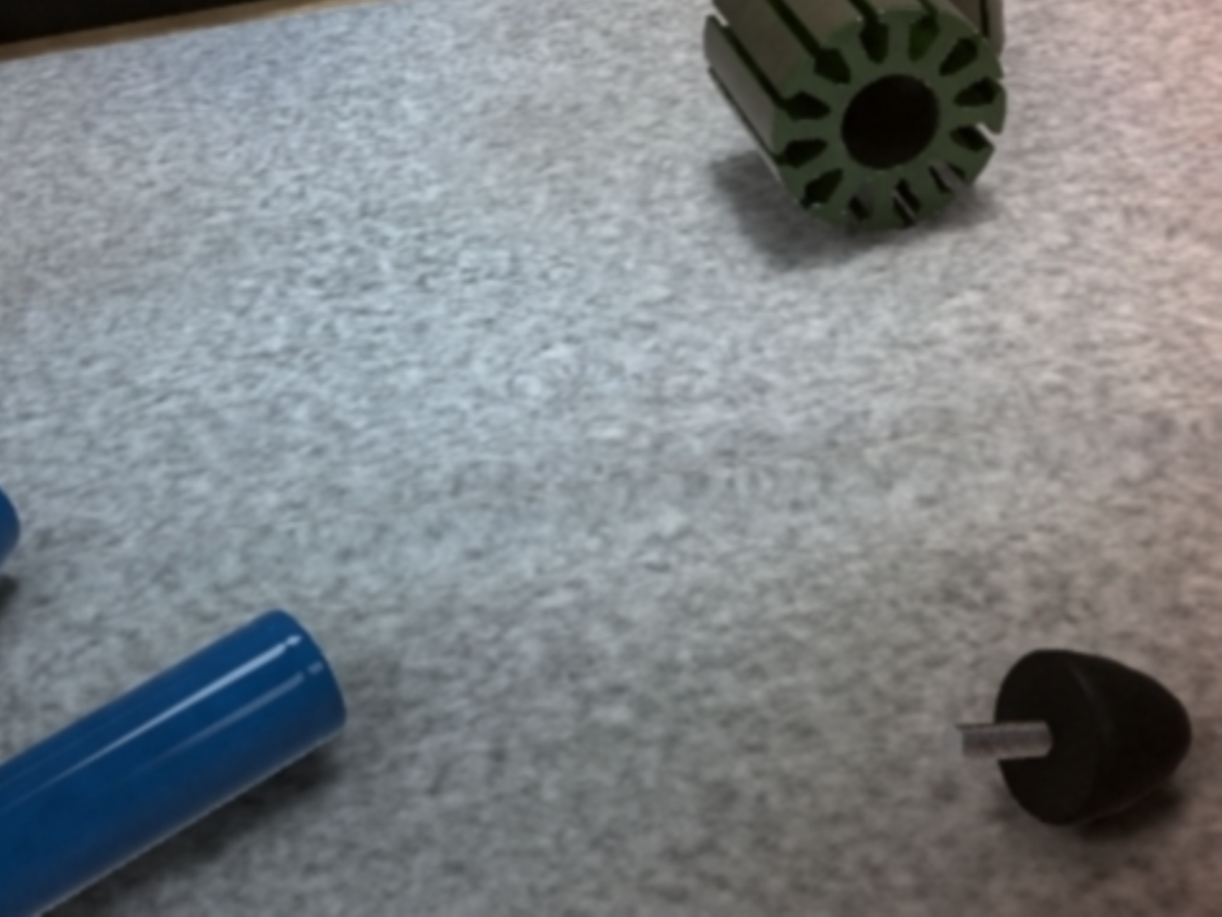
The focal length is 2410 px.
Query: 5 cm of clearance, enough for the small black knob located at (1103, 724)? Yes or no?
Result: Yes
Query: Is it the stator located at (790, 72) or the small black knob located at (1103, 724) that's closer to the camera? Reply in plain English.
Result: The small black knob.
